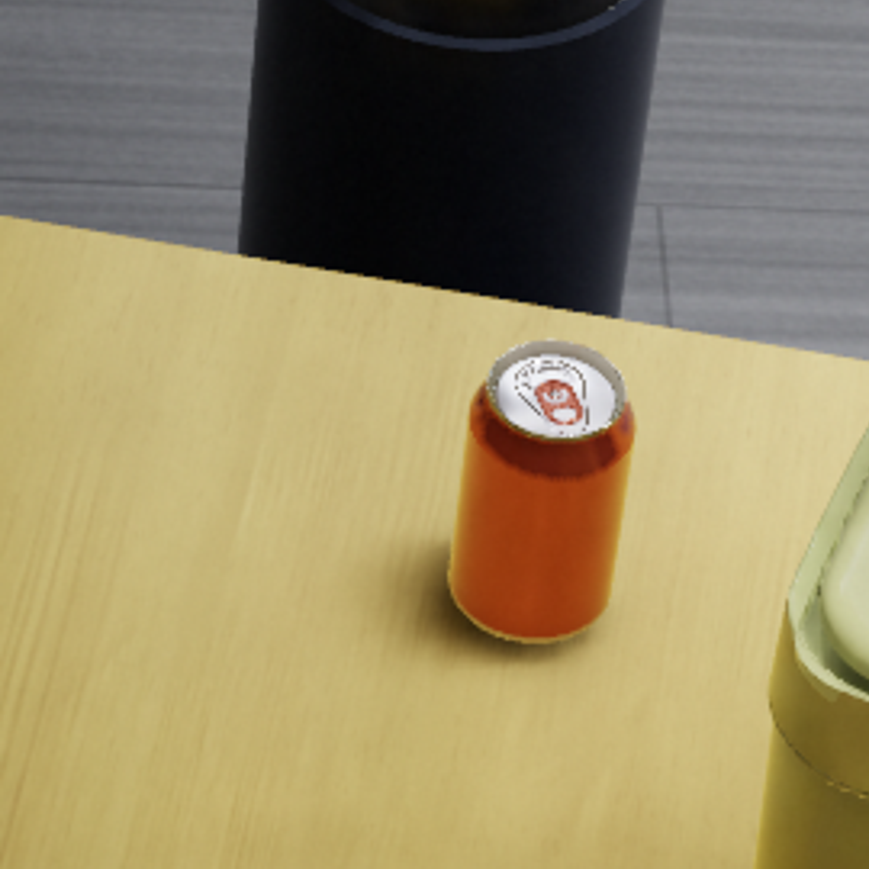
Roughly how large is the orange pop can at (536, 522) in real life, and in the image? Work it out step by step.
Actual size ~ 12.0 cm
Endpoints: (519, 639), (564, 341)
Size in pixels = sqrt((564 - 519)**2 + (639 - 341)**2) = 301 px
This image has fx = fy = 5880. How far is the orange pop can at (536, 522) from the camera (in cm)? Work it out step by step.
Distance = focal length * actual size / size in pixels = 5880 * 12.0 / 301 = 234.4 cm
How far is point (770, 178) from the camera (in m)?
3.646
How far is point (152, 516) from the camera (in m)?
2.321
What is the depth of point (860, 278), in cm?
359.2
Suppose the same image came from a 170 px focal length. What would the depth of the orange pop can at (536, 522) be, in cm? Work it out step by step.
Distance = focal length * actual size / size in pixels = 170 * 12.0 / 301 = 6.8 cm
